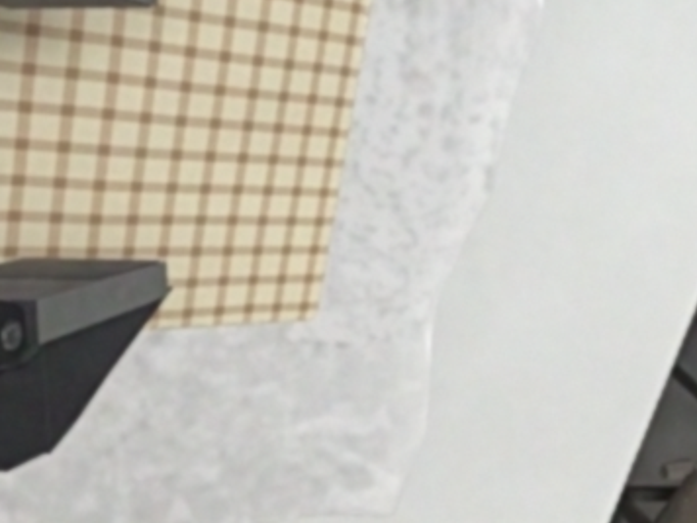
Find the depth of the surface at 631,263. -> 35.0 cm
Find the depth of the surface at 161,44. -> 20.1 cm
Find the depth of the surface at 525,320. -> 33.1 cm
Find the depth of the surface at 525,414. -> 34.8 cm
